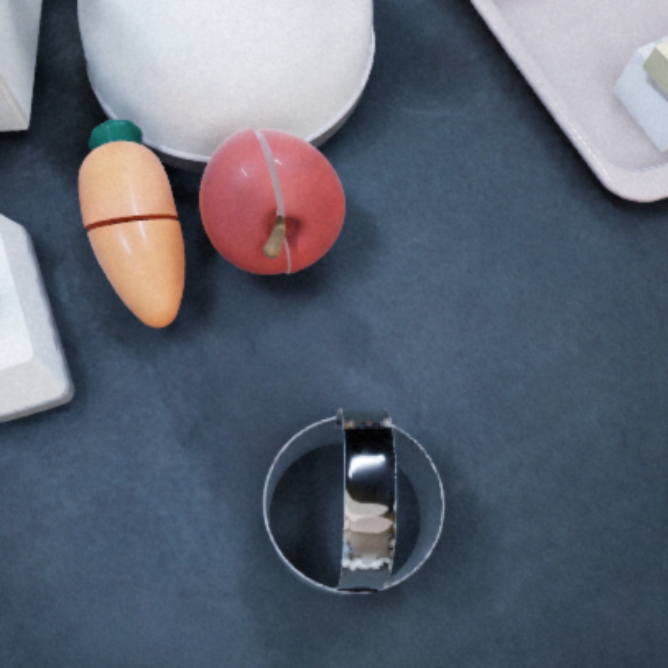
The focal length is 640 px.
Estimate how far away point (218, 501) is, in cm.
23.1
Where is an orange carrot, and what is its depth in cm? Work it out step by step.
Pixel: (145, 229)
Opposite edges: (106, 121), (157, 327)
Apparent size = √((157 − 106)² + (327 − 121)²) = 212 px
Physical size ≈ 8.2 cm
Distance from the camera = focal length × physical size / apparent size = 640 × 8.2 / 212 = 24.8 cm
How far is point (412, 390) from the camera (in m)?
0.241
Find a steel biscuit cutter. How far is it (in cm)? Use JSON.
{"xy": [361, 555], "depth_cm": 16.0}
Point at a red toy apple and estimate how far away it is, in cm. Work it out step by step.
Pixel: (285, 209)
Opposite edges: (199, 200), (345, 200)
Apparent size = 345 − 199 = 146 px
Physical size ≈ 5.1 cm
Distance from the camera = focal length × physical size / apparent size = 640 × 5.1 / 146 = 22.4 cm
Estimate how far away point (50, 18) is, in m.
0.295
